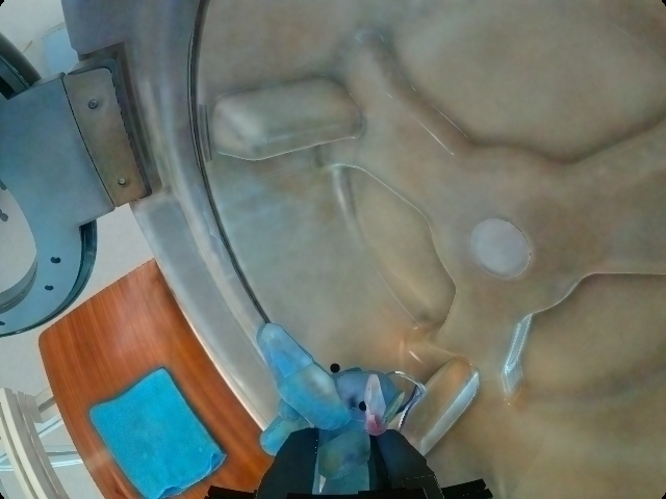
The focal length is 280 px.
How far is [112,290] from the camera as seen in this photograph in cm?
25.6

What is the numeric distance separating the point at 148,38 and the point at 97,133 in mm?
45

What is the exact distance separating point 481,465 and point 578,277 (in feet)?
0.375

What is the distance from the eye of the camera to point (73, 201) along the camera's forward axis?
0.309ft

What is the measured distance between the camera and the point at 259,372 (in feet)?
0.571

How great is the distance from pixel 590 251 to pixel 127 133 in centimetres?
18.6

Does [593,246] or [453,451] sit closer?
[593,246]

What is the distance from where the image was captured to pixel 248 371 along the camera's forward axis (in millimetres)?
172

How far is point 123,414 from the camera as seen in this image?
0.619ft

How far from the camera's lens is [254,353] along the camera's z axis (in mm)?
176

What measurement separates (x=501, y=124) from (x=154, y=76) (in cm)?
13.4

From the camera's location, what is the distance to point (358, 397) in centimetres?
10.1

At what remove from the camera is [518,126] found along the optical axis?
8.7cm

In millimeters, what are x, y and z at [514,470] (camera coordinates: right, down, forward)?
(96, 116, 95)

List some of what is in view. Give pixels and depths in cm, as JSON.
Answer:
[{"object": "blue folded cloth", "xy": [154, 457], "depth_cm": 17.6}, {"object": "blue plush toy", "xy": [354, 399], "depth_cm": 10.0}]

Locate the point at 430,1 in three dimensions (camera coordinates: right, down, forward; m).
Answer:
(0.040, -0.101, 0.080)

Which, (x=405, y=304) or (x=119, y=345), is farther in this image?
(x=119, y=345)
